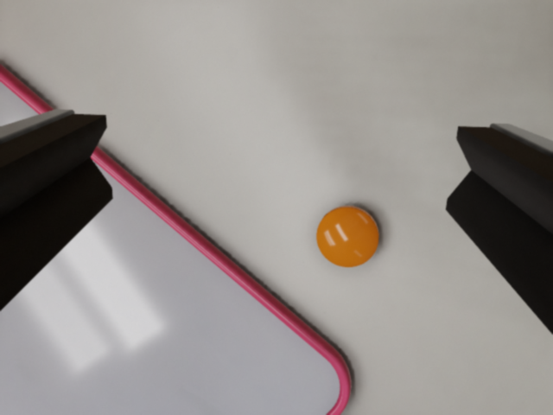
z offset the spot at (85,380) from the spot at (505,326) - 0.048 m
the small orange magnet at (349,245) z-depth - 0.241 m
true distance the small orange magnet at (349,245) to the spot at (320,303) - 0.039 m
camera depth of the spot at (276,99) - 0.247 m
the spot at (544,56) camera distance - 0.219 m
lens-to-spot at (218,387) distance - 0.276 m
the spot at (505,326) / the spot at (544,56) distance - 0.125 m
